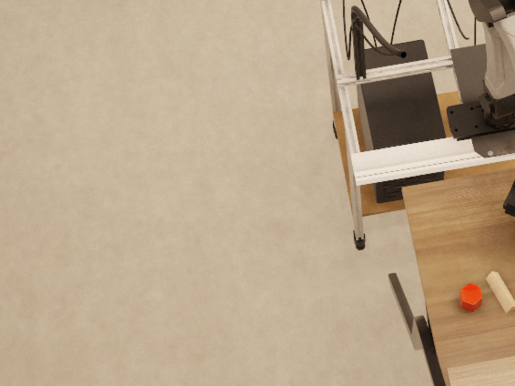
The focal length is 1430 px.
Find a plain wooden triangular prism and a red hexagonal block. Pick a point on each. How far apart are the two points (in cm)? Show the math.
Plain wooden triangular prism: pixel (492, 278), depth ≈ 262.9 cm
Red hexagonal block: pixel (466, 294), depth ≈ 259.2 cm
Offset across the image ≈ 5.8 cm
Depth offset = 262.9 - 259.2 = 3.7 cm
Straight-line distance = √(offset across the image² + depth offset²) = √(5.8² + 3.7²) = 6.9 cm
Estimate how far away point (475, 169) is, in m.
3.354
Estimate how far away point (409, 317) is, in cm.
303.6
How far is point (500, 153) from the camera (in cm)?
277.9
